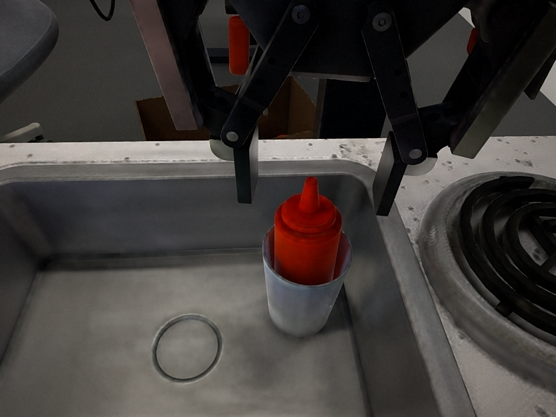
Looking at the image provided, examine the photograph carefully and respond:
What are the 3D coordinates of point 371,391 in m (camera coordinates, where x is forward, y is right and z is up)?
(0.219, 0.052, -0.101)

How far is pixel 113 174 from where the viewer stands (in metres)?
0.24

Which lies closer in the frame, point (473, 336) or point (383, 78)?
point (383, 78)

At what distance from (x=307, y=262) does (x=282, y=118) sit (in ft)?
3.02

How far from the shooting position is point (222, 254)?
11.33 inches

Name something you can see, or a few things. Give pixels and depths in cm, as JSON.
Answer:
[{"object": "cup", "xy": [305, 301], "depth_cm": 20.7}]

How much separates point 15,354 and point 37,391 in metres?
0.03

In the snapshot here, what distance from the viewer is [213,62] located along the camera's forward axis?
1.46 m

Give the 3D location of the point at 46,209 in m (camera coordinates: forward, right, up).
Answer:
(0.252, -0.146, -0.001)

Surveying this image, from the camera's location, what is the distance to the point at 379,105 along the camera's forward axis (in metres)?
0.47

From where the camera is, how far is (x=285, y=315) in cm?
22.8

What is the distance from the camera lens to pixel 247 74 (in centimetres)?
15.2

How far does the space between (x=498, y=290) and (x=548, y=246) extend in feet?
0.17

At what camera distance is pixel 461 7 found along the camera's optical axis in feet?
0.42

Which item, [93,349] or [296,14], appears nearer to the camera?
[296,14]

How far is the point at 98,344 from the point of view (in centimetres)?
23.9

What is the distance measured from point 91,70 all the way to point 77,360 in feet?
4.68

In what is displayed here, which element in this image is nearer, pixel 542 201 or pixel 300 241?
pixel 300 241
